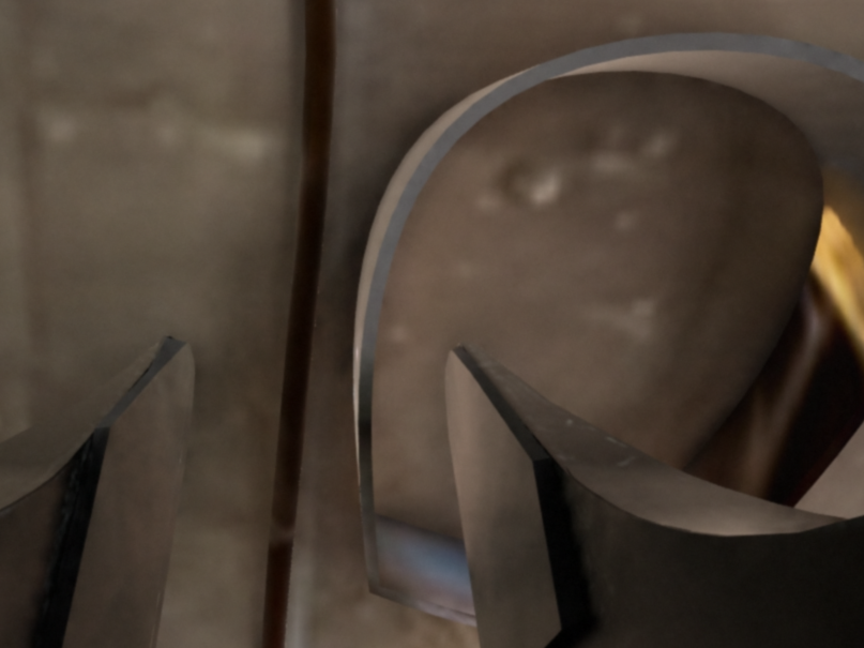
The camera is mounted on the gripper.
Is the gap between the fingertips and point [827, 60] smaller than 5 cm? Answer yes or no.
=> no
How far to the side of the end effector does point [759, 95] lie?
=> right 8.8 cm
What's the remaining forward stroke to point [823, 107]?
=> 3.0 cm
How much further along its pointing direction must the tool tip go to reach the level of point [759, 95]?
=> 4.1 cm
